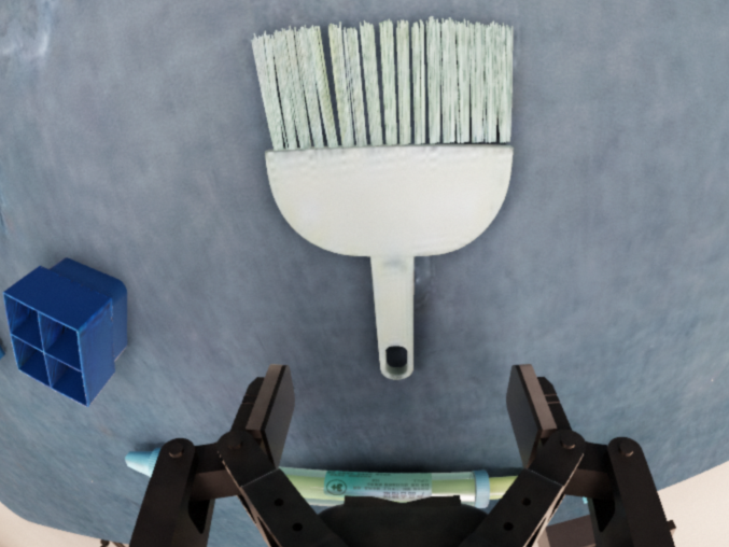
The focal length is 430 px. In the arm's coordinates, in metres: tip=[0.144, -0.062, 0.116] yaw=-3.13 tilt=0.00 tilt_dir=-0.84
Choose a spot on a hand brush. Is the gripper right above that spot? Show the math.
Hand brush: at (451, 200)
Spot straight below the gripper: (400, 291)
Gap right in the picture: about 0.026 m
Gap up in the picture: about 0.051 m
Picture right, in the arm's axes = (cos(yaw), sin(yaw)) = (cos(-3.13), sin(-3.13)) = (-1.000, -0.012)
Picture up, in the arm's axes = (-sin(yaw), cos(yaw)) = (0.012, -1.000)
Move = gap right * picture right + gap up * picture up = 0.026 * (-1.000, -0.012) + 0.051 * (0.012, -1.000) = (-0.025, -0.051) m
Goal = tip + move = (0.144, -0.062) + (-0.025, -0.051) = (0.119, -0.113) m
Distance to move = sqrt((-0.025)^2 + (-0.051)^2) = 0.057 m
Lined up (within 0.02 m)? 0.057 >= 0.02, so no
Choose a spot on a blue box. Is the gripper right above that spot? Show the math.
Blue box: at (79, 314)
Spot straight below the gripper: (400, 291)
Gap right in the picture: about -0.180 m
Gap up in the picture: about 0.003 m
Picture right, in the arm's axes = (cos(yaw), sin(yaw)) = (cos(-3.13), sin(-3.13)) = (-1.000, -0.012)
Picture up, in the arm's axes = (-sin(yaw), cos(yaw)) = (0.012, -1.000)
Move = gap right * picture right + gap up * picture up = -0.180 * (-1.000, -0.012) + 0.003 * (0.012, -1.000) = (0.180, -0.001) m
Goal = tip + move = (0.144, -0.062) + (0.180, -0.001) = (0.324, -0.063) m
Distance to move = sqrt(0.180^2 + (-0.001)^2) = 0.180 m
Lined up (within 0.02 m)? 0.180 >= 0.02, so no
